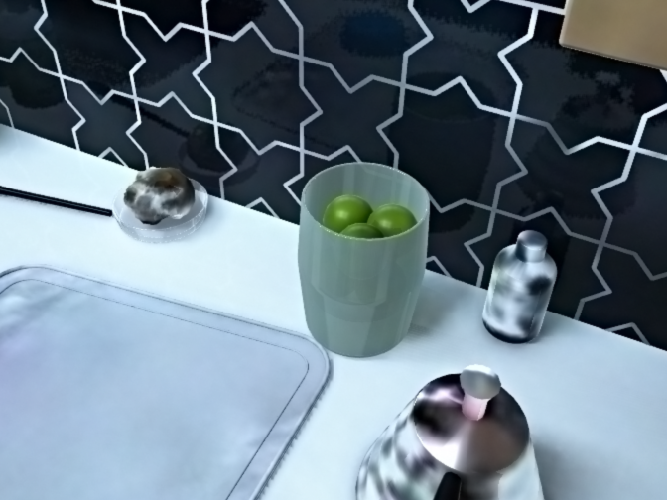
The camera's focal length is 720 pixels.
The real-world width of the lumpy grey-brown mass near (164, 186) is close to 7.6cm.
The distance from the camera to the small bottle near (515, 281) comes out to 66.7cm.
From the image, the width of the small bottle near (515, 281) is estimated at 5.9cm.
